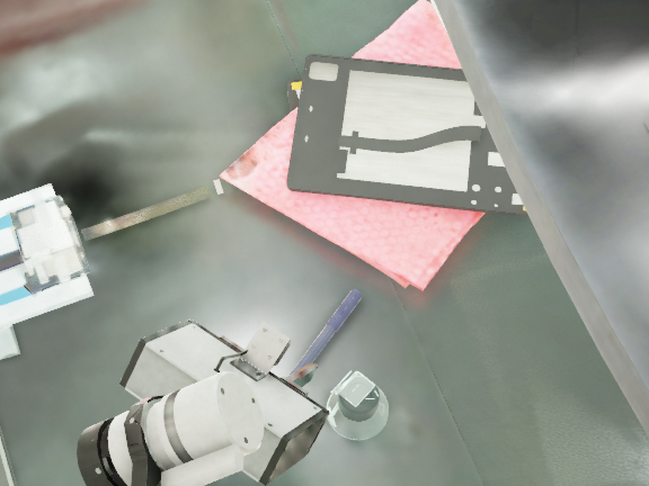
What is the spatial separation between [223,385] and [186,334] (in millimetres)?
227

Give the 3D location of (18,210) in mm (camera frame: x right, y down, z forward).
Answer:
(-296, -31, 1319)

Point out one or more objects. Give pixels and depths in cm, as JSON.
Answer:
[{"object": "long thin flat strip", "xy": [115, 226], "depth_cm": 131.6}, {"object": "blue marker pen", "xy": [350, 299], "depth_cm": 127.0}, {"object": "white square plate", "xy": [30, 260], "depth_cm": 129.3}]

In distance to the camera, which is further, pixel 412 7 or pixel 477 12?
pixel 412 7

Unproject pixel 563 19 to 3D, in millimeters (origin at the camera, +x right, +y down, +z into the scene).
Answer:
(143, -133, 821)

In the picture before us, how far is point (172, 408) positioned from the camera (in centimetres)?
87.7

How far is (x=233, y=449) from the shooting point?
0.858 meters

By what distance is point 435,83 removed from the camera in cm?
137.2

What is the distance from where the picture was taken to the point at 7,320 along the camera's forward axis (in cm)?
126.5

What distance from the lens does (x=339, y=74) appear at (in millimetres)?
1375

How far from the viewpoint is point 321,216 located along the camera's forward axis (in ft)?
4.273

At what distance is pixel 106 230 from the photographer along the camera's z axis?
1.314 meters

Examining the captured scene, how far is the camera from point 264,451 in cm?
102.6

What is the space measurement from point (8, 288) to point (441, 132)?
0.442 meters

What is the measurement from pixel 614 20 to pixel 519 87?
0.255 ft

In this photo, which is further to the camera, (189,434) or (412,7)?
(412,7)

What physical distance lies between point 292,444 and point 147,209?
375mm

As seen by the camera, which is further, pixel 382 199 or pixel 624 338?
pixel 382 199
